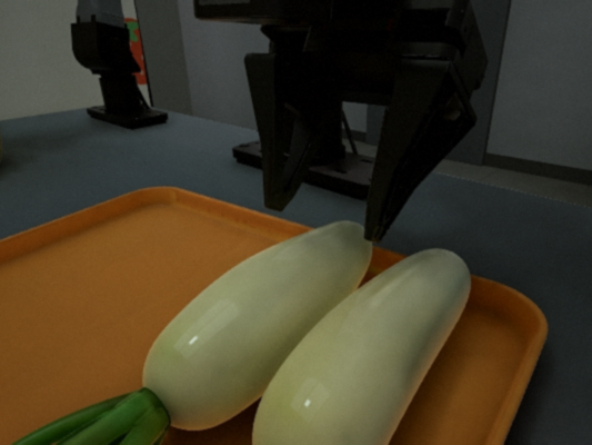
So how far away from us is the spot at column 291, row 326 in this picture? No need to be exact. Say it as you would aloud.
sixteen centimetres
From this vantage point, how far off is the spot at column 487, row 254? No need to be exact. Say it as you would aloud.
twenty-eight centimetres
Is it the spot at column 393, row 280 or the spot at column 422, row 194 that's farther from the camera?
the spot at column 422, row 194
